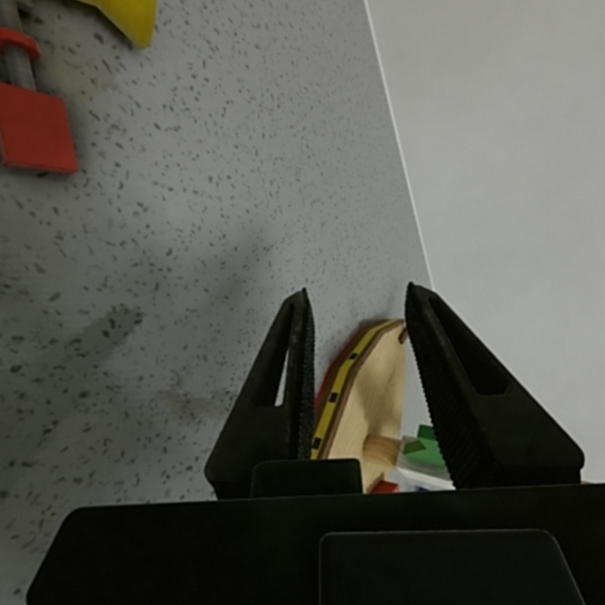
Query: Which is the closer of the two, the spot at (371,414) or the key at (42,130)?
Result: the key at (42,130)
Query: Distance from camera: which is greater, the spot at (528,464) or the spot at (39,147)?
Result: the spot at (39,147)
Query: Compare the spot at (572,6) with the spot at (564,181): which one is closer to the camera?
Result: the spot at (572,6)
